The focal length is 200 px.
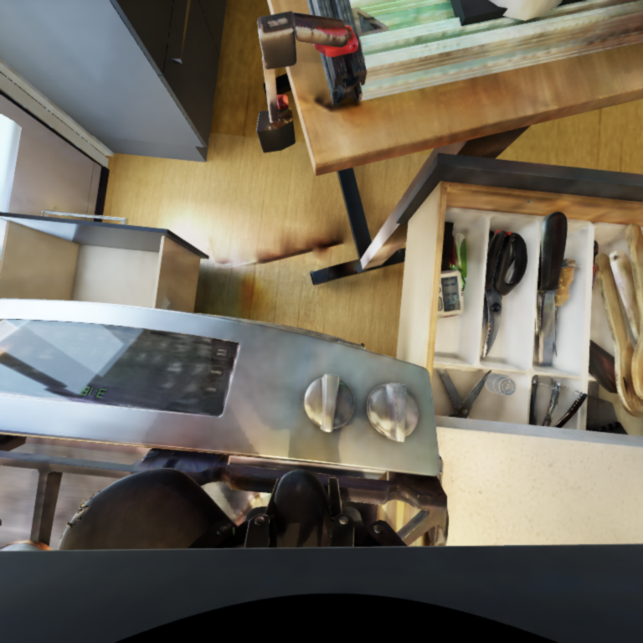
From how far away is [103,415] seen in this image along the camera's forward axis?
208 mm

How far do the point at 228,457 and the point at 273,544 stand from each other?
118mm

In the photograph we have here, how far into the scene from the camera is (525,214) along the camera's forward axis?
1.172 ft

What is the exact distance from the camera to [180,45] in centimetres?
82.8

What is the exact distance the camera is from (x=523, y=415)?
34.9cm

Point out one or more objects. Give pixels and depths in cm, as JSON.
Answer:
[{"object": "range knob", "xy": [319, 404], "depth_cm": 20.6}, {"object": "scissors", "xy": [500, 258], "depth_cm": 37.1}, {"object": "utensil drawer", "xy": [460, 172], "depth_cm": 30.0}]

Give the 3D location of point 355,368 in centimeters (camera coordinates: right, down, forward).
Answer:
(4.0, 5.6, 23.8)

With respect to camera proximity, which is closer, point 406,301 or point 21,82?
point 406,301

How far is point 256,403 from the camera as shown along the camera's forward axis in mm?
219

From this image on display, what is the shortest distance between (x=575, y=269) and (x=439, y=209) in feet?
0.987

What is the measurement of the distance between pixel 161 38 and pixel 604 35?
126.4cm

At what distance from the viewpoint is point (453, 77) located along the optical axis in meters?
0.261

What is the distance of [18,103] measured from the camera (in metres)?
0.831

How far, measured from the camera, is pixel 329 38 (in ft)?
0.698

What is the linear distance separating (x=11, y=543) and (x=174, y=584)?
1.237ft

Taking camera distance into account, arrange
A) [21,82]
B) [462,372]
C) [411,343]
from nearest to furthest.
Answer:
[411,343]
[462,372]
[21,82]

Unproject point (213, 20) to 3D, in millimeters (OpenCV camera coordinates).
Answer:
(-542, -1515, 1013)

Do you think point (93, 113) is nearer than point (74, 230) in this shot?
No
